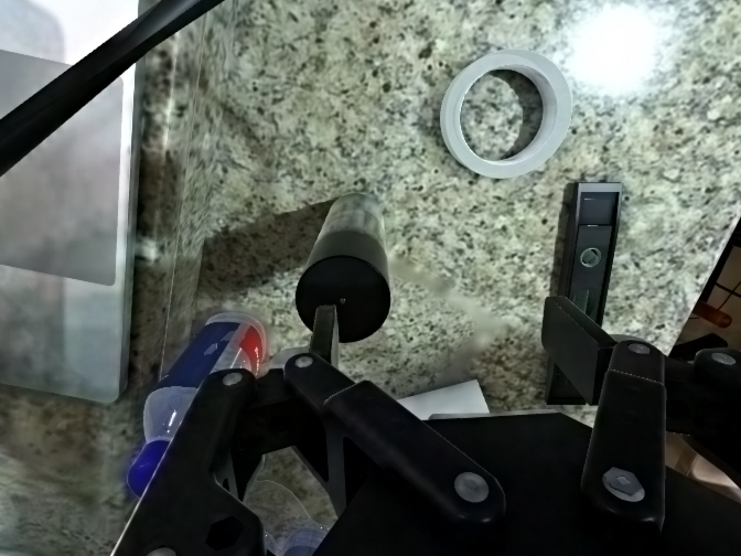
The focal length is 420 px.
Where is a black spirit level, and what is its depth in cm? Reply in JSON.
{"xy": [576, 275], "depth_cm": 38.7}
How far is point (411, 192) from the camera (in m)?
0.38
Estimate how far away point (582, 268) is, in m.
0.39
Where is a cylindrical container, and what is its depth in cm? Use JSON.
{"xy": [346, 217], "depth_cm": 29.4}
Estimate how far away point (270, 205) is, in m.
0.39
